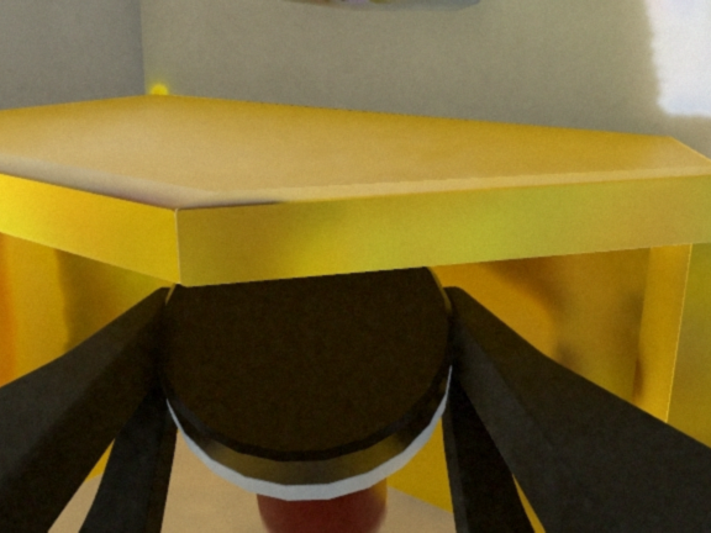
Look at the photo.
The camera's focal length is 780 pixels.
**Question:** Work out how far the surface at [261, 109] is from the surface at [412, 154]. Use inches. Leave out the unit.
**Answer:** 2.6

**Question:** How far back from the lens is the surface at [340, 459] (inches)? Leave out the unit.
**Answer:** 4.0

**Question:** Camera distance of the surface at [294, 62] (inches)? Leave out the unit.
**Answer:** 7.0

**Question:** How far off is the surface at [412, 154] from whoever took this picture (inches)? Leave out the unit.
**Answer:** 4.6

**Question:** What depth does the camera see the surface at [263, 175] at (inches)? Leave out the unit.
**Answer:** 4.0

**Question:** Has the surface at [261, 109] got more than 9 inches of space between it and the camera? True or false?
**Answer:** false

**Question:** Guess how far the surface at [225, 165] is from the lens. Use inches. Leave out the unit.
**Answer:** 4.3

